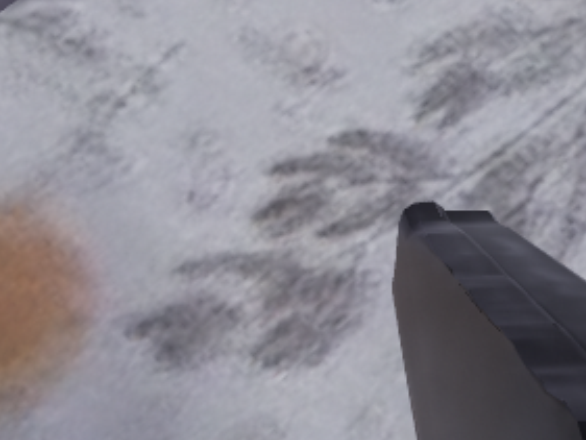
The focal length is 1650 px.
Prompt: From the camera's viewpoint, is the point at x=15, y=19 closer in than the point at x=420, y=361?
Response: no

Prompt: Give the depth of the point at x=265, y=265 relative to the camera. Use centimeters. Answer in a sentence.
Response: The camera is 22.9 centimetres from the point at x=265, y=265.

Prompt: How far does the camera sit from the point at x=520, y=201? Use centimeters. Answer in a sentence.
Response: I'd estimate 23.1 centimetres.

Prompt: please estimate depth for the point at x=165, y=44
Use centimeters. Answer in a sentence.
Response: I'd estimate 23.8 centimetres.

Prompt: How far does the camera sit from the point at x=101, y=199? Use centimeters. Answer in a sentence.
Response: I'd estimate 23.2 centimetres.

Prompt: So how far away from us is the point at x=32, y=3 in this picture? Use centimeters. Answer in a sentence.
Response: The point at x=32, y=3 sits about 24.0 centimetres away.

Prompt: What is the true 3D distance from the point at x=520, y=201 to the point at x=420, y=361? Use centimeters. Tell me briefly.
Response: Around 9.2 centimetres, point to point.

